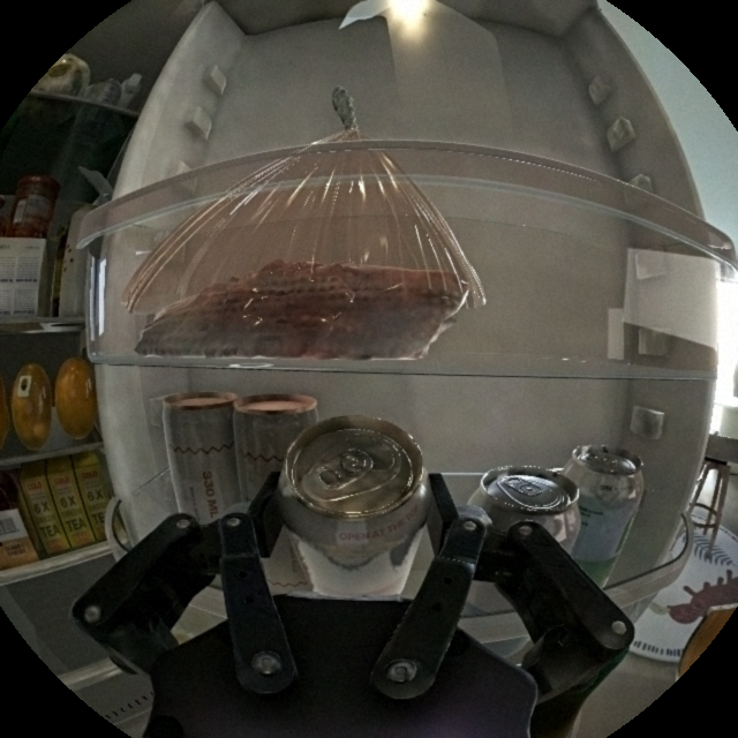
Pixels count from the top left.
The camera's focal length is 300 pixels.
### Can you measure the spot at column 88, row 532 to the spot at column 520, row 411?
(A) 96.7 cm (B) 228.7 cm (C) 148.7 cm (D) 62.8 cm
(D) 62.8 cm

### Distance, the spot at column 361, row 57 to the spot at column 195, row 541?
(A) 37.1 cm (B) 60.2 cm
(A) 37.1 cm

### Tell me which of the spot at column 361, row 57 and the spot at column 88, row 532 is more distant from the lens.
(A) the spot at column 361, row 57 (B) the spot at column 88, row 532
(B) the spot at column 88, row 532

